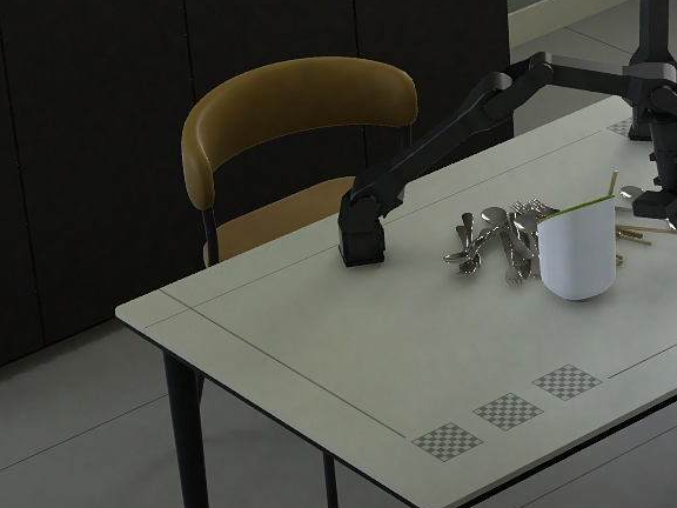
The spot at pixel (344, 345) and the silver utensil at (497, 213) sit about 45 cm from each other.
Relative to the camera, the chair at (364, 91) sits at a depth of 531 cm.
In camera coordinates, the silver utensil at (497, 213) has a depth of 457 cm.
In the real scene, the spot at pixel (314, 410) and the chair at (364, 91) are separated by 132 cm, point to point.
